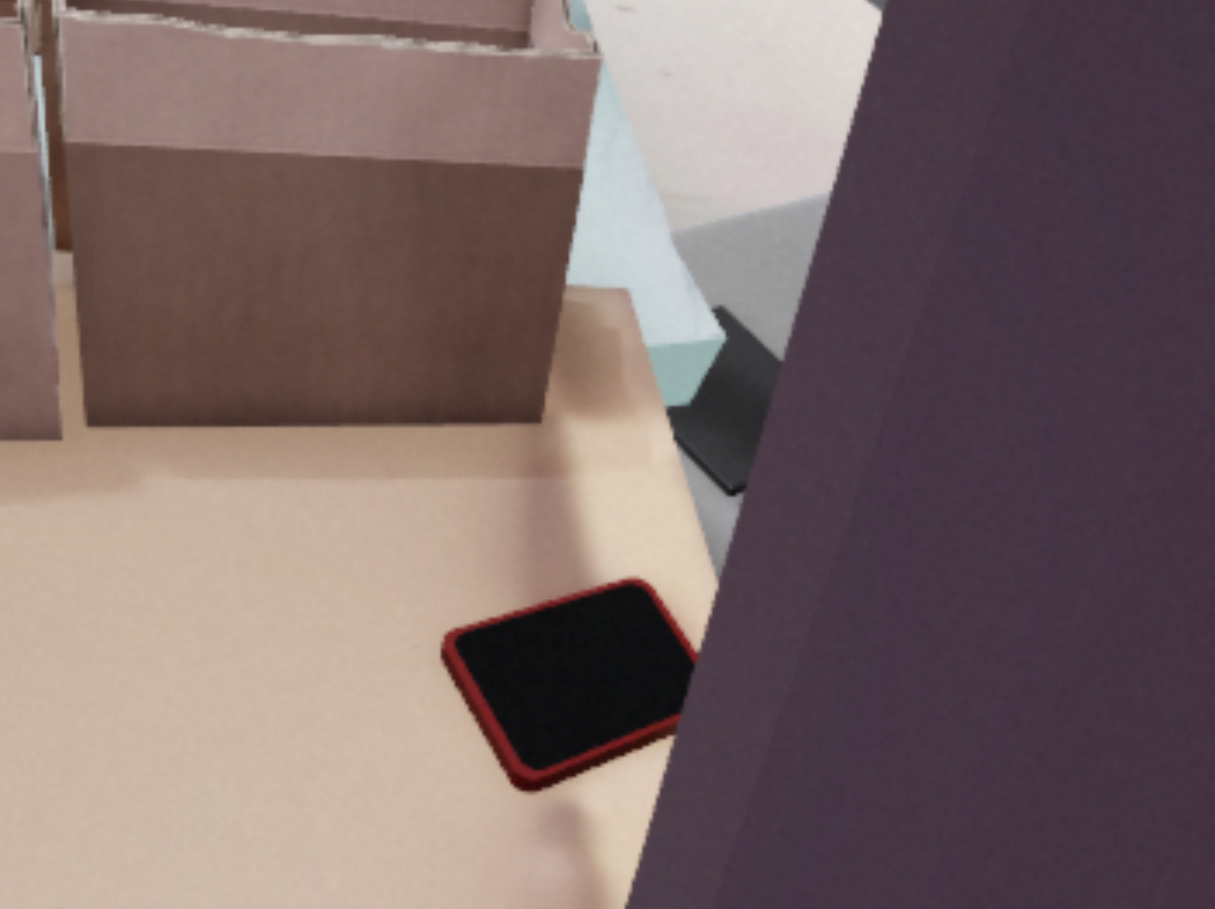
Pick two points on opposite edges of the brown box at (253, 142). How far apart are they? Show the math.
Physical span ≈ 19.8 cm
Opposite edges: (63, 142), (590, 142)
Span in the image = 590 - 63 = 527 px
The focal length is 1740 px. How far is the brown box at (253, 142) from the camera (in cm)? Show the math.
Distance = focal length * physical span / span in the image = 1740 * 19.8 / 527 = 65.4 cm
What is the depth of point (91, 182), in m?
0.664
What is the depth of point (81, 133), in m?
0.648
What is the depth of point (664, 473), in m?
0.833
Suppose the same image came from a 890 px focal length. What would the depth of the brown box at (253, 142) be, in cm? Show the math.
Distance = focal length * physical span / span in the image = 890 * 19.8 / 527 = 33.4 cm
